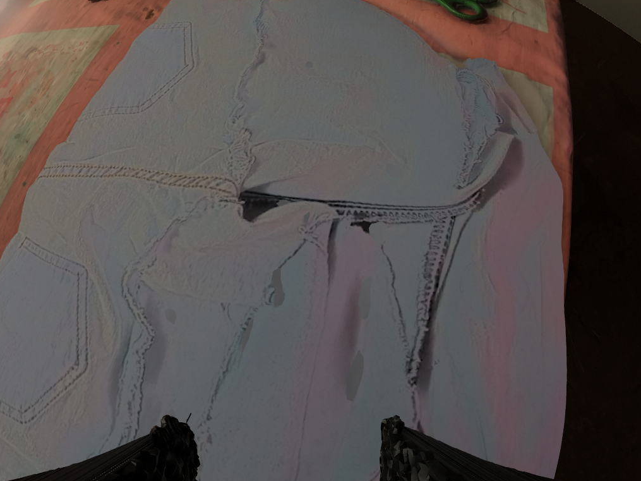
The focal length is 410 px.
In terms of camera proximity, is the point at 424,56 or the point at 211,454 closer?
the point at 211,454

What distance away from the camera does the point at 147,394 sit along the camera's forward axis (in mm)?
196

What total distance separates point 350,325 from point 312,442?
0.061 meters

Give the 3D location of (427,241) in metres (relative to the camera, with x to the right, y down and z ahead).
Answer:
(0.057, 0.000, 0.217)

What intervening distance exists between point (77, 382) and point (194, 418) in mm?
79

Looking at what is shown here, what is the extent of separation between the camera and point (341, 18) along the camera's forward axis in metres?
0.295

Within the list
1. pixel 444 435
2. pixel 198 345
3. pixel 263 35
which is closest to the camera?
pixel 444 435

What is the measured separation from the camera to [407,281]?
21.0 cm

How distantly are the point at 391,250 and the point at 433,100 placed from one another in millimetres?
109

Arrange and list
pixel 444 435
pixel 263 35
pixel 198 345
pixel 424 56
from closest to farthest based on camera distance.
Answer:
pixel 444 435 → pixel 198 345 → pixel 424 56 → pixel 263 35

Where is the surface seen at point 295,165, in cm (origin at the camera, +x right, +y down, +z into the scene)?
(-1.4, -4.5, 24.3)

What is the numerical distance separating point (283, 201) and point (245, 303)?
63 millimetres

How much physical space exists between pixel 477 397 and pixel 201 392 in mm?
139

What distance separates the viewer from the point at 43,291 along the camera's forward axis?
22.9cm

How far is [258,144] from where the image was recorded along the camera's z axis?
0.826 ft

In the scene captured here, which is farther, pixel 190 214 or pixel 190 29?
pixel 190 29

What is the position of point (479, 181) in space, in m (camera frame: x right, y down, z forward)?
(0.092, -0.034, 0.227)

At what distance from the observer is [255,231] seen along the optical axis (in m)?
0.229

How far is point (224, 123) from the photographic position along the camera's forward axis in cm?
26.2

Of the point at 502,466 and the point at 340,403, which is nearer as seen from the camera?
the point at 502,466

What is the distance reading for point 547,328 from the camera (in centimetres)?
19.2

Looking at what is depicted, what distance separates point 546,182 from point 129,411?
272 mm

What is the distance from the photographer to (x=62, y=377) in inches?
8.02
